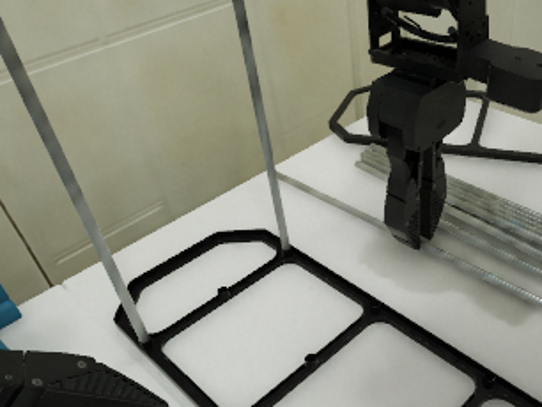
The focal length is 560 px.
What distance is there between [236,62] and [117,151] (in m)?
0.24

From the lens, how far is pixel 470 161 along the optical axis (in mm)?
711

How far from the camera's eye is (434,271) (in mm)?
556

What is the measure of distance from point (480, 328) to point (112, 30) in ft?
2.08

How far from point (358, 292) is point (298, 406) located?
5.35 inches

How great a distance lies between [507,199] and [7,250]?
2.224ft

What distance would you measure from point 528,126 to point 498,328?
0.40m

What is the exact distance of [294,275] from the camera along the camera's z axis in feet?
1.93

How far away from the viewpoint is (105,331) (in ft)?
1.87

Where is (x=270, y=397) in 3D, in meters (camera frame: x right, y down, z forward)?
(0.001, 0.164, 0.467)

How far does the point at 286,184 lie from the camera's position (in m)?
0.73

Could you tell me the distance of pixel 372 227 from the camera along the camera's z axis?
63.2cm

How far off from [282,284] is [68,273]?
0.48m

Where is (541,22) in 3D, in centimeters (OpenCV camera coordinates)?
(65.2, -44.0, 128.0)

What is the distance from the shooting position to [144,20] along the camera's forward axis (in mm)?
857

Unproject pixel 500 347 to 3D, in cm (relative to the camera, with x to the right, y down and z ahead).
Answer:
(20.5, 13.0, 46.2)

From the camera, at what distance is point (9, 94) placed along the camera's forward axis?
0.79 metres

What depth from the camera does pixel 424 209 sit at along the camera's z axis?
57.3 cm
